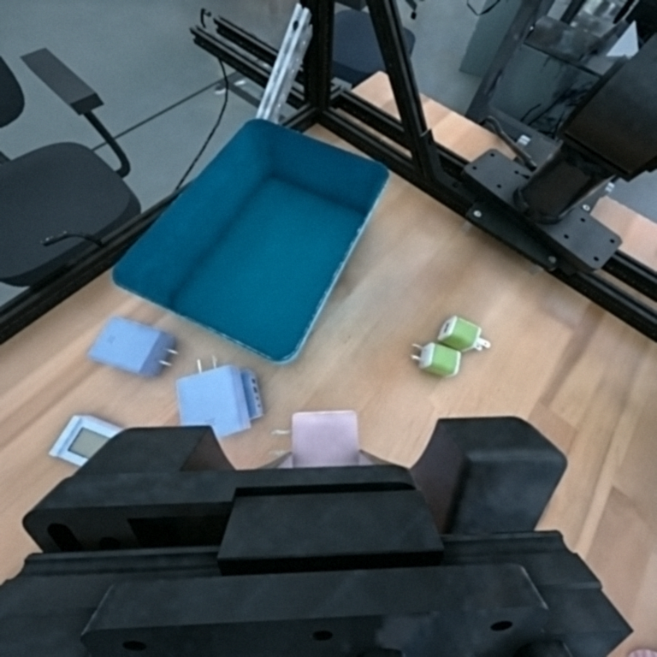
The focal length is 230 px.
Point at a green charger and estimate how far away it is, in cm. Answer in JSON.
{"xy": [461, 333], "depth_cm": 25.0}
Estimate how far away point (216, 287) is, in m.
0.280
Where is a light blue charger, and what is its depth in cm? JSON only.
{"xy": [116, 340], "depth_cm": 22.7}
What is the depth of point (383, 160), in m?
0.357
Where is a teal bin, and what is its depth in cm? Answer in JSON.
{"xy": [251, 270], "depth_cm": 28.9}
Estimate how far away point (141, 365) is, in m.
0.221
